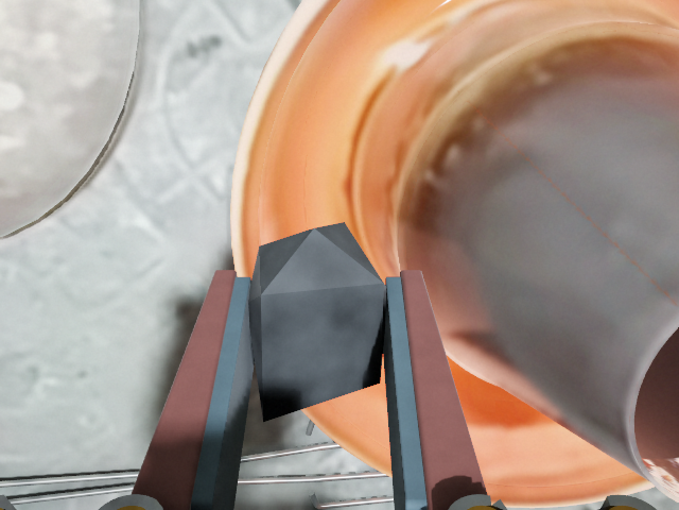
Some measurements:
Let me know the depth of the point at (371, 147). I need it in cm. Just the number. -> 39.7
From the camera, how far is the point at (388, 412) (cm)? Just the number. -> 15.3
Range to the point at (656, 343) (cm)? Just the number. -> 22.9
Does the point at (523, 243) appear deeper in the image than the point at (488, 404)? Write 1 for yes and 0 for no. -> 0
